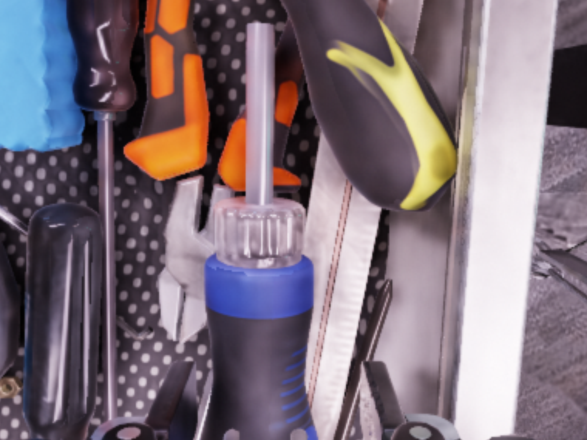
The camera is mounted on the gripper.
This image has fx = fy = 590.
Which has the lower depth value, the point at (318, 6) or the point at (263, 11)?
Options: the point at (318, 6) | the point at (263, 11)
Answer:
the point at (318, 6)
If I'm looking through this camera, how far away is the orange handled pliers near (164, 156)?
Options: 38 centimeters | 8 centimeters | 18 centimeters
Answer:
18 centimeters
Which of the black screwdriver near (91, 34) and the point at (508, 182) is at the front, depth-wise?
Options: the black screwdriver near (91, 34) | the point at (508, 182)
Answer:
the point at (508, 182)
